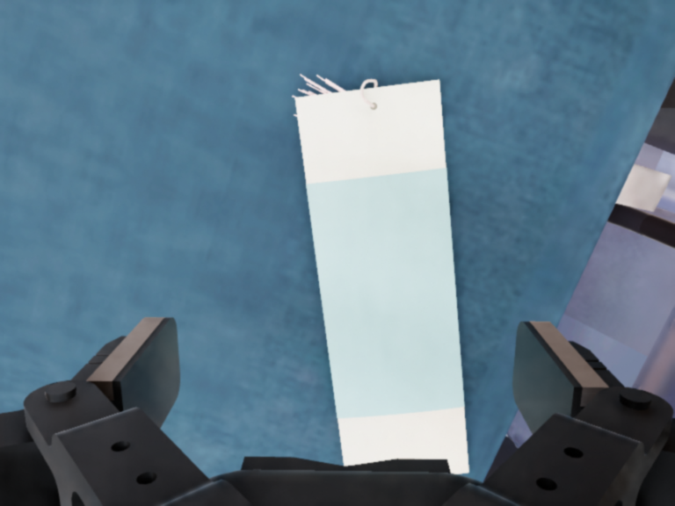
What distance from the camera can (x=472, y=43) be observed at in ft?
0.905

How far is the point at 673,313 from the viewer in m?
0.466

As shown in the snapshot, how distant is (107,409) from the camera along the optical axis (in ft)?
0.328

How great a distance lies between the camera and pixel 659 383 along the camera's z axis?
46.6cm

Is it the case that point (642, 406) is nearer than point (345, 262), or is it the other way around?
point (642, 406)

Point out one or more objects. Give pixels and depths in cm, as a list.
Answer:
- green cream strip (405,222): 29.4 cm

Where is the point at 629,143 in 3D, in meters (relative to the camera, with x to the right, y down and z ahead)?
(0.141, -0.053, 0.285)

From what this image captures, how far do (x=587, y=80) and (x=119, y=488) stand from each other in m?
0.274

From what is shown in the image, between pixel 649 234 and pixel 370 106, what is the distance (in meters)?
0.157

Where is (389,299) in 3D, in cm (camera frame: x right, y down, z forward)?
(2.7, 2.4, 30.4)

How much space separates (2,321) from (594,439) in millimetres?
320

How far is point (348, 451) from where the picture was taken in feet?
1.074

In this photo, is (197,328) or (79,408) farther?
(197,328)

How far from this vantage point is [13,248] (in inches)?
12.12

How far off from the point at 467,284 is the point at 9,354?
0.250 m

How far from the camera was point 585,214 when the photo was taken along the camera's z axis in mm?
294

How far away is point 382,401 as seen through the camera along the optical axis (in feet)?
1.044

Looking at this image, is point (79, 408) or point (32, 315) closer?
point (79, 408)
